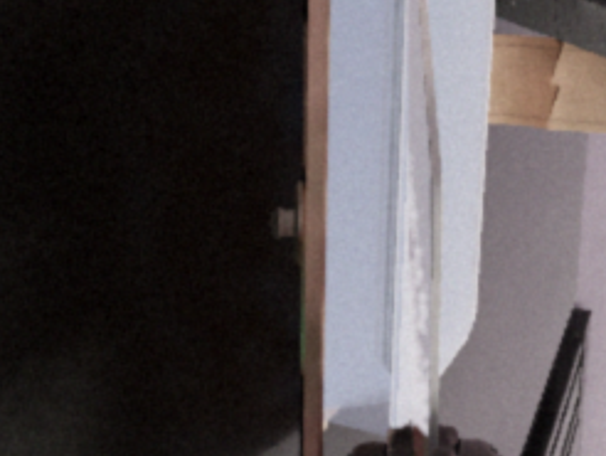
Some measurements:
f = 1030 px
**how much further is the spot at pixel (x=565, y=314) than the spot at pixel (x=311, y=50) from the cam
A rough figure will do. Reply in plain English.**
The additional distance from the camera to the spot at pixel (x=565, y=314), beyond the spot at pixel (x=311, y=50), is 46cm.

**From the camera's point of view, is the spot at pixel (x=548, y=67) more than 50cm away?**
no

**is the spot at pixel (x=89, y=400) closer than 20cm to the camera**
yes

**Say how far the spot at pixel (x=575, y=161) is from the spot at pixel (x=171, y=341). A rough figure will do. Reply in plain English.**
As the crow flies, the spot at pixel (x=575, y=161) to the spot at pixel (x=171, y=341) is 41cm.

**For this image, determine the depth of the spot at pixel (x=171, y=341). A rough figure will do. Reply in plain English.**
From where the picture was taken, the spot at pixel (x=171, y=341) is about 13cm away.

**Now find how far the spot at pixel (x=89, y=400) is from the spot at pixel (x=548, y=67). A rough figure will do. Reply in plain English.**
The distance separating the spot at pixel (x=548, y=67) and the spot at pixel (x=89, y=400) is roughly 16cm.

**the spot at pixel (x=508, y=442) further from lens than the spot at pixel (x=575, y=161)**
no

